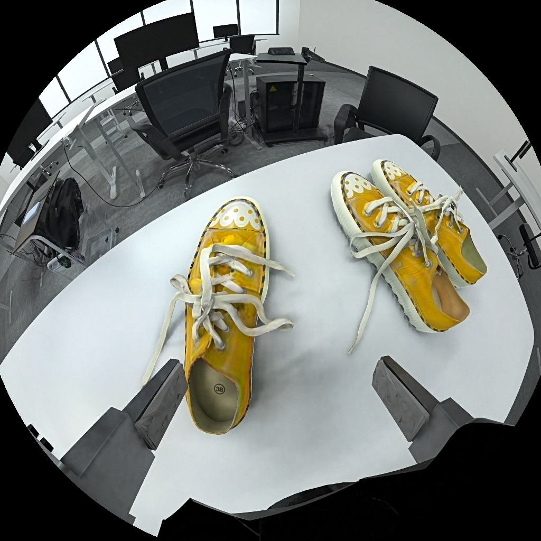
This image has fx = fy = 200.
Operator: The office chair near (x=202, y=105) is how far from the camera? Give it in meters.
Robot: 0.729 meters
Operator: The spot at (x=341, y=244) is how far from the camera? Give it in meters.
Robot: 0.244 meters
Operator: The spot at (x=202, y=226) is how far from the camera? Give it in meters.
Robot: 0.254 meters
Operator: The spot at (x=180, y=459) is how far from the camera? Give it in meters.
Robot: 0.144 meters
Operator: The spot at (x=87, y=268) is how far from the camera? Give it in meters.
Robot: 0.233 meters
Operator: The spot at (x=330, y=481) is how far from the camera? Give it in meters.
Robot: 0.134 meters
